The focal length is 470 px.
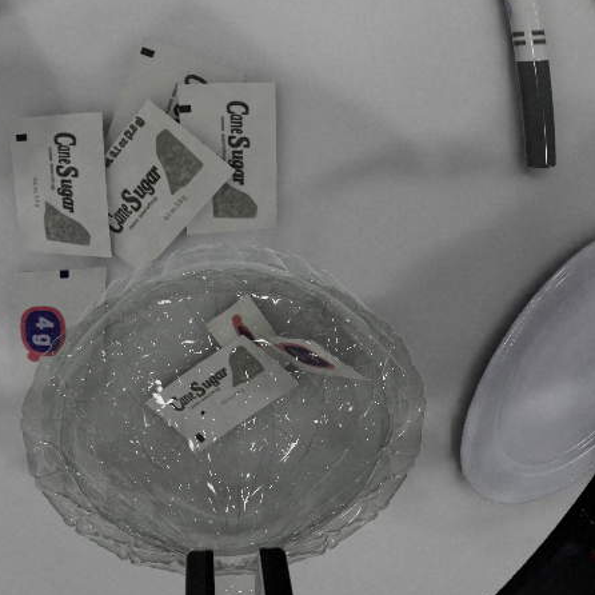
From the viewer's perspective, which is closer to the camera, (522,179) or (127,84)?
(127,84)

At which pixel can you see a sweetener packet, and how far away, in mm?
(72, 199), 158 mm

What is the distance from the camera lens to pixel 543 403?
0.858 feet

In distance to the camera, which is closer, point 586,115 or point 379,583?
point 586,115

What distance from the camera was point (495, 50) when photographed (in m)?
0.174

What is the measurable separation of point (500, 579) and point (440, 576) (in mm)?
87

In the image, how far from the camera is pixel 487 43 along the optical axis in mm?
172

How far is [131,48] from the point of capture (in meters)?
0.145

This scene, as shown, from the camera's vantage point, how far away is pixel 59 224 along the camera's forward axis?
161 millimetres

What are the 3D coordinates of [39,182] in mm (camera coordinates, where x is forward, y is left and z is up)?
(153, 95, 42)

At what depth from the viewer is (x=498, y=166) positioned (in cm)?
19.5

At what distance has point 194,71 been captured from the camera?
0.152 meters

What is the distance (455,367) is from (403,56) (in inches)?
5.85

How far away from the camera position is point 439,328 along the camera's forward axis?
221 mm

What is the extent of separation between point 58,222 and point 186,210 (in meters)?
0.050

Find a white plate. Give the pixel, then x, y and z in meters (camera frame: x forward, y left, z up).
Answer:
(510,447), at (0.270, -0.135, -0.095)

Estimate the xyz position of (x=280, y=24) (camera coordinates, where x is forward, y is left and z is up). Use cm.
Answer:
(15.3, 0.2, 9.9)

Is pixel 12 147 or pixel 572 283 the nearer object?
pixel 12 147

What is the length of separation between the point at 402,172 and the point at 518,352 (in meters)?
0.115

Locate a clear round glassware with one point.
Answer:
(191,379)
